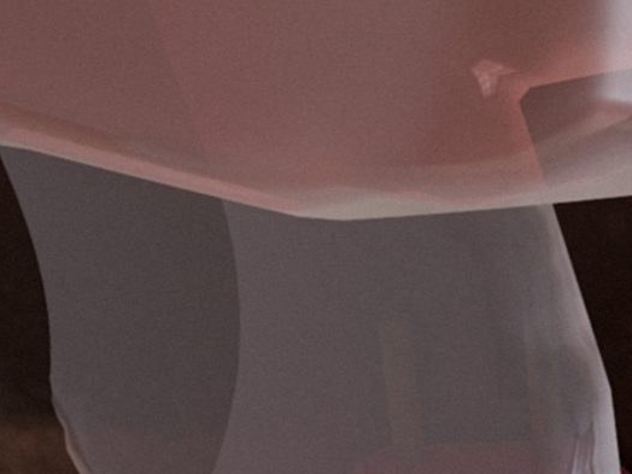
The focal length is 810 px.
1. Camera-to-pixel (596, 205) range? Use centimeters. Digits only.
8.1
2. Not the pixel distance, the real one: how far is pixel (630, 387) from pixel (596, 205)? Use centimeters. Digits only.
2.5
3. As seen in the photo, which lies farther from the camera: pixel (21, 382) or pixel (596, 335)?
pixel (21, 382)
